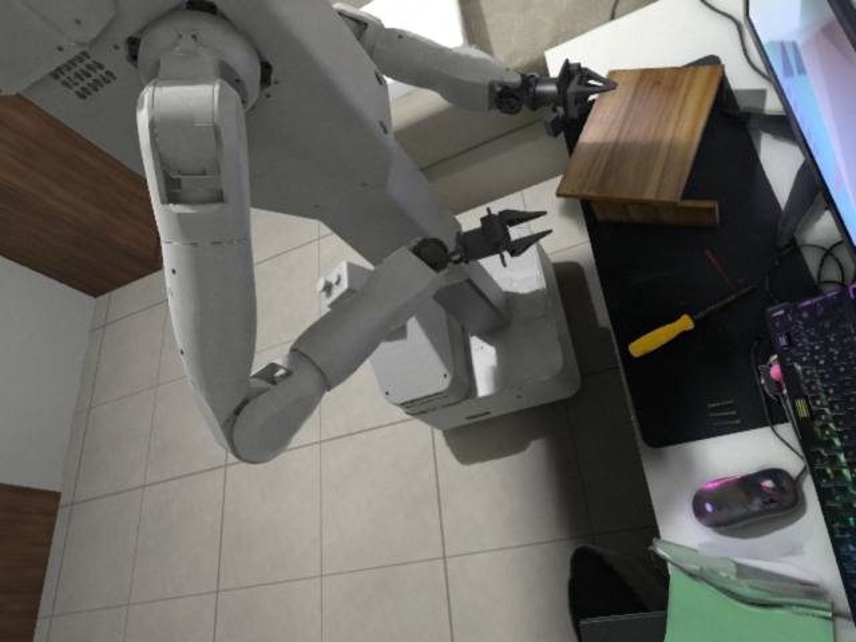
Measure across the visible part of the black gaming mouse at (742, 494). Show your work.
Real span ≈ 6.2 cm
Opposite edges: (738, 475), (749, 521)
Apparent span = √((749 − 738)² + (521 − 475)²) = 47 px
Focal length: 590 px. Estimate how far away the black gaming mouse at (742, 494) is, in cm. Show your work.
Distance = focal length × real span / apparent span = 590 × 6.2 / 47 = 77.8 cm
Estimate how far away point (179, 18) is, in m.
0.75
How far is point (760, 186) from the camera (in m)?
1.01
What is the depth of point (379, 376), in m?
1.65
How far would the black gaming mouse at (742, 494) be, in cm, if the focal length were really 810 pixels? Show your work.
Distance = focal length × real span / apparent span = 810 × 6.2 / 47 = 106.9 cm
